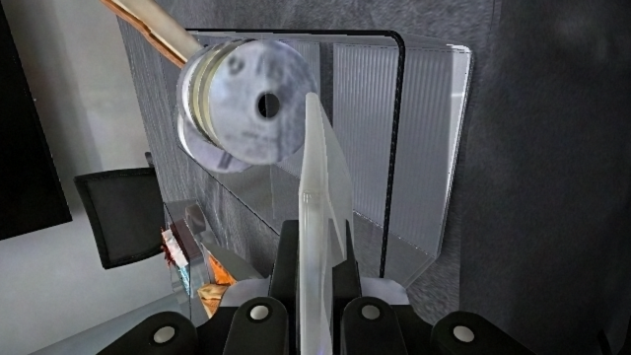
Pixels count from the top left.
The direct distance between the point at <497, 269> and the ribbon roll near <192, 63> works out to 251 mm.
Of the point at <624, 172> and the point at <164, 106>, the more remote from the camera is the point at <164, 106>.
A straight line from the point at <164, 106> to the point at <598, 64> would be 658 mm long.
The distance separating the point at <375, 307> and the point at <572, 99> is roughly 189 mm.
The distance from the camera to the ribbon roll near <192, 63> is 253 mm.
